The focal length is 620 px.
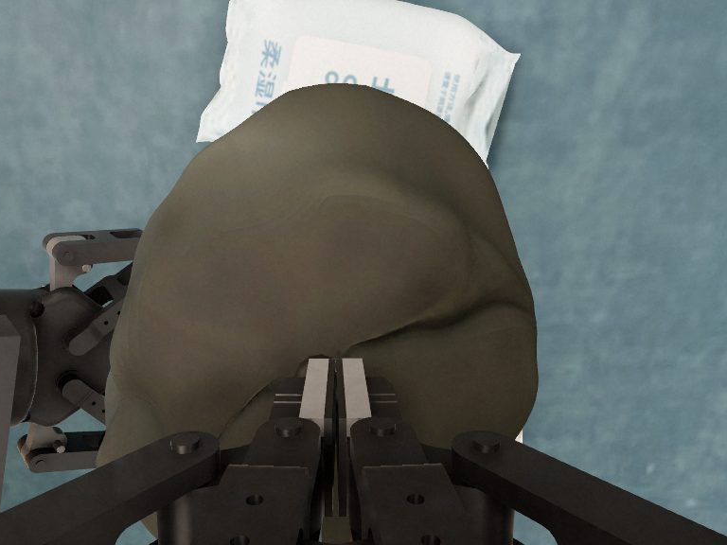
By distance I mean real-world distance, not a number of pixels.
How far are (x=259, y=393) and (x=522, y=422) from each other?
0.09m

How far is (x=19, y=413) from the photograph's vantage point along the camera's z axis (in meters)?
0.30

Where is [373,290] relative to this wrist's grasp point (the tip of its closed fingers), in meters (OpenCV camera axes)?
(0.010, -0.028, 0.033)

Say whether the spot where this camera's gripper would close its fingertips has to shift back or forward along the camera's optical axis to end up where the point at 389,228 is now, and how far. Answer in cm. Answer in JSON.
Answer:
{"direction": "forward", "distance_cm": 3.5}

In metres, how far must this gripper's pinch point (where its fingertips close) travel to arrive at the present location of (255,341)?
0.04

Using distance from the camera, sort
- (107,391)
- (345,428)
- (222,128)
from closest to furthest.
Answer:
(345,428), (107,391), (222,128)

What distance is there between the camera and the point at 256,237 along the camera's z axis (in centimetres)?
18.8

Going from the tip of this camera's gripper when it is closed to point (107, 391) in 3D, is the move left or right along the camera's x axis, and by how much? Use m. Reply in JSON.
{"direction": "left", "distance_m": 0.099}

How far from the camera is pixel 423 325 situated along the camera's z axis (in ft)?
0.62

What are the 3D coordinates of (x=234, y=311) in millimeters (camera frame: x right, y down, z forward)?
(-39, 12, 184)

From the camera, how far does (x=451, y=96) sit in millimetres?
403

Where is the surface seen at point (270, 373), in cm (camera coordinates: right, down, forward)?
(-2.8, 3.0, 18.1)

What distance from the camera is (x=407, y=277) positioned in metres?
0.19

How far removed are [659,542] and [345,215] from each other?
12.6 centimetres

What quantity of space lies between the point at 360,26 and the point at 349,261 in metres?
0.26

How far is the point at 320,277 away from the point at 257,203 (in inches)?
1.32

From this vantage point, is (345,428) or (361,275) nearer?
(345,428)

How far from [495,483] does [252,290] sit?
104 mm

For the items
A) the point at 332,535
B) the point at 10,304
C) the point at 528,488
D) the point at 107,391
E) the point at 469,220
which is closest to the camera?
the point at 528,488

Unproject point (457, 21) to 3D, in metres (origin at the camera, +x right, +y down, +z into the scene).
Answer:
(0.061, -0.163, 0.403)

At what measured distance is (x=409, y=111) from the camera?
0.812 feet

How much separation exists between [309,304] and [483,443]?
8.7 centimetres

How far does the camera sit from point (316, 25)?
0.39 metres

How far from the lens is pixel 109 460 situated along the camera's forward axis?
20.8cm

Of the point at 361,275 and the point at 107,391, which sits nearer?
the point at 361,275

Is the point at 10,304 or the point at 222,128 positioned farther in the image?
the point at 222,128

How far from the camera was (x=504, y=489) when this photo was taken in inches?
3.97
